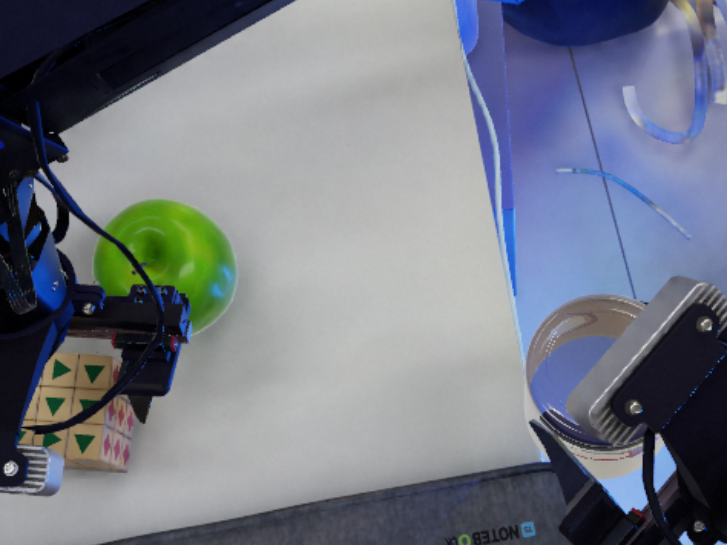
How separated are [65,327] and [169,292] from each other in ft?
0.183

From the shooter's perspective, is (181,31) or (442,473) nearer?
(181,31)

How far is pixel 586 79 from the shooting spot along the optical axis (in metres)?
1.640

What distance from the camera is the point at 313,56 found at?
2.887ft

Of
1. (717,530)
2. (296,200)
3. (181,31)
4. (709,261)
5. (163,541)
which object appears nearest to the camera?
(181,31)

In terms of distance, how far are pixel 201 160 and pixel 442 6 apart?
0.178 metres

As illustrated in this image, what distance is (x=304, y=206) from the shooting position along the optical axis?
2.805 feet

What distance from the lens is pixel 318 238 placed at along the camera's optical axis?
0.849 metres

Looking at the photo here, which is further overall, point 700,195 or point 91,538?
point 700,195

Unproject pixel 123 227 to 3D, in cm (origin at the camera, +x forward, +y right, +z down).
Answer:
(79.0, -13.4, -2.5)

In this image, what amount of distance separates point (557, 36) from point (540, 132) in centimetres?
11.6

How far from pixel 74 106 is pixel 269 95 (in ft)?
1.031

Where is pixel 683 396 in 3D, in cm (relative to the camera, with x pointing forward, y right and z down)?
(57.1, 13.0, 5.0)

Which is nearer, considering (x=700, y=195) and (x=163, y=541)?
(x=163, y=541)

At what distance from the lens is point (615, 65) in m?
1.641

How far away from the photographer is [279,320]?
0.838m

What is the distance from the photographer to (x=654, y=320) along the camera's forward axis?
1.894 feet

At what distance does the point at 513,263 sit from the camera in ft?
4.748

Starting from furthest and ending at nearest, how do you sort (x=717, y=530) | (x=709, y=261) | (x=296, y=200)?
1. (x=709, y=261)
2. (x=296, y=200)
3. (x=717, y=530)

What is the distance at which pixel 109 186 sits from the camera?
2.862ft

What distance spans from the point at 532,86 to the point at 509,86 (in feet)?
0.088

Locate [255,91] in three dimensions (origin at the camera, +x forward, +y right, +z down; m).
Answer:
(0.878, -0.067, -0.112)

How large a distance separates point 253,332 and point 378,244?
9.0cm
